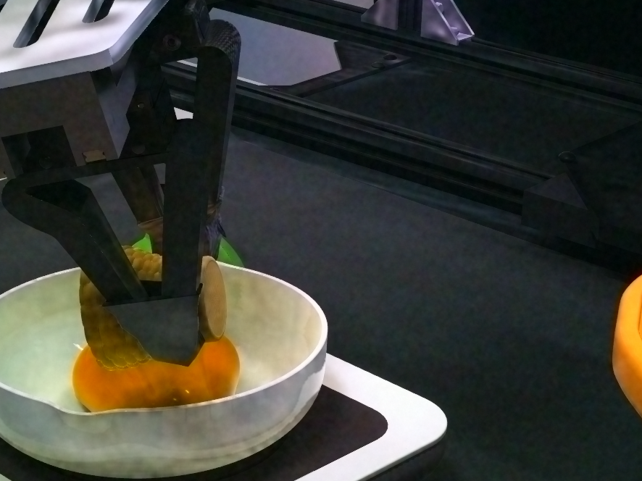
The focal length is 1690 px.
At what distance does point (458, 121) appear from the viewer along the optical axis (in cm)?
95.4

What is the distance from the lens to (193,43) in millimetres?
473

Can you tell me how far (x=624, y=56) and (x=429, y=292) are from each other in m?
0.313

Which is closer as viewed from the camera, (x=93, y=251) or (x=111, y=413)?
(x=93, y=251)

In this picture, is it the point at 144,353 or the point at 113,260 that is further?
the point at 144,353

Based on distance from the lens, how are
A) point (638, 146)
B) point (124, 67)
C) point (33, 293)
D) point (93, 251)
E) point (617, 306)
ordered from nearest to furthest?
1. point (124, 67)
2. point (93, 251)
3. point (33, 293)
4. point (617, 306)
5. point (638, 146)

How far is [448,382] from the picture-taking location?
653mm

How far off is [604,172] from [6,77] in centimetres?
45.4

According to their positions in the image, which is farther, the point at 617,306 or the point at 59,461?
the point at 617,306

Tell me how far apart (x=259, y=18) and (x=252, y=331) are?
58.8cm

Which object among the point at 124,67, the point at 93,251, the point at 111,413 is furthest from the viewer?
the point at 111,413

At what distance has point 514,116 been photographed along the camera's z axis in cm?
96.6

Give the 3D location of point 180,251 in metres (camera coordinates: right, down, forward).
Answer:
(-0.037, 0.003, 0.441)

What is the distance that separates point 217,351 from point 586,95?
49.4cm

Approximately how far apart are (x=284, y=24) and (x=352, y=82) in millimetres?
127

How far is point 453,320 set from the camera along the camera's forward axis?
706mm

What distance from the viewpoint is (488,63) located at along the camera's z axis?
3.380 ft

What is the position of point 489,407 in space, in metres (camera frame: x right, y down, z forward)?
(0.063, 0.063, 0.636)

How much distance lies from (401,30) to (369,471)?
0.575 meters

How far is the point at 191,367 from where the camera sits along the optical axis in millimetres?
524

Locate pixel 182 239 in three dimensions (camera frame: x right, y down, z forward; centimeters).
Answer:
(-3.6, 0.0, 43.7)

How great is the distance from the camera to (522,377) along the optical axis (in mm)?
659

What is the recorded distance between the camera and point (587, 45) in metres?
0.995
